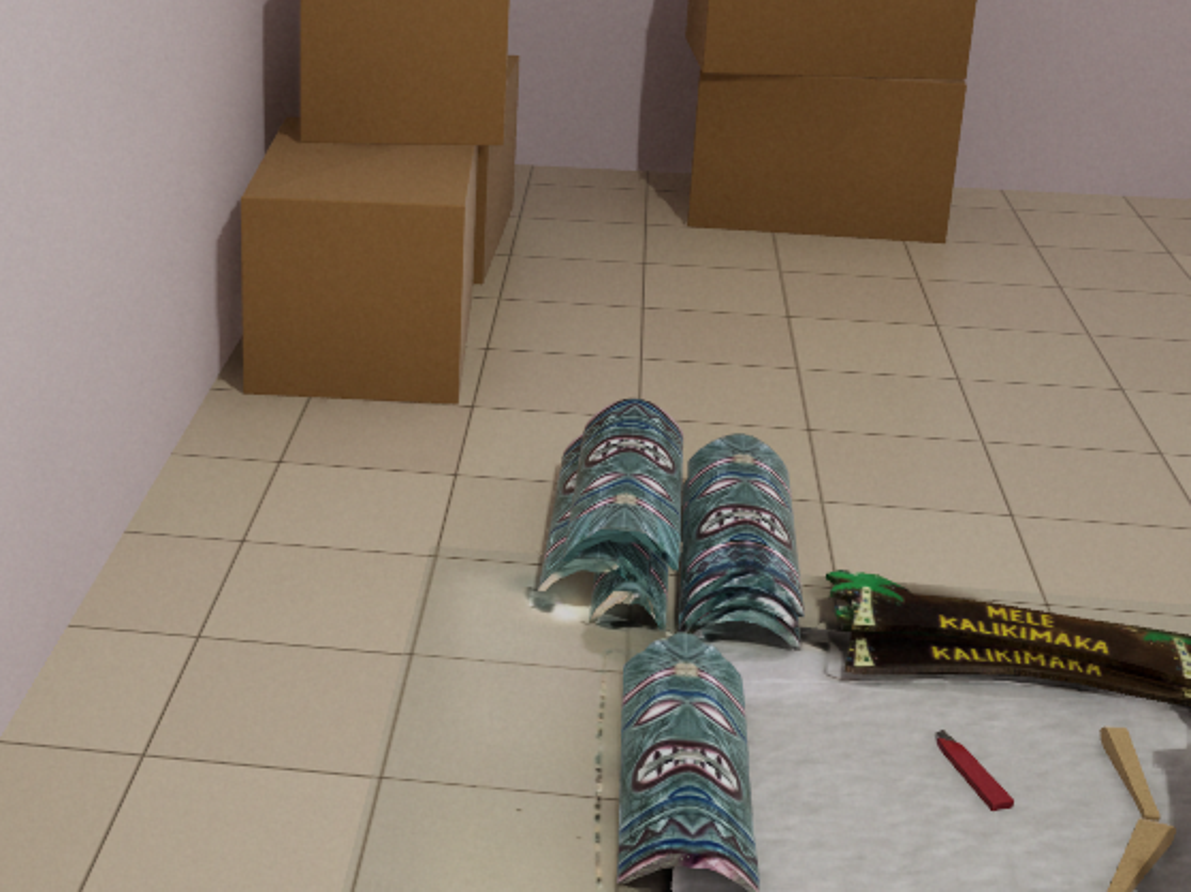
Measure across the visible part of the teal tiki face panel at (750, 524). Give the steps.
Physical size ≈ 16.0 cm
Endpoints: (687, 524), (793, 524)
Size in pixels = 793 - 687 = 106 px
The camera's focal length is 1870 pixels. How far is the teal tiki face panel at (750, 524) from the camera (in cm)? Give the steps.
Distance from the camera = focal length × physical size / size in pixels = 1870 × 16.0 / 106 = 282.3 cm
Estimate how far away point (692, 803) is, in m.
2.157
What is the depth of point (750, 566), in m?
2.614
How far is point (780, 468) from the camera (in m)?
3.008
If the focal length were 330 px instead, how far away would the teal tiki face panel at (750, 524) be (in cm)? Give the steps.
Distance from the camera = focal length × physical size / size in pixels = 330 × 16.0 / 106 = 49.8 cm
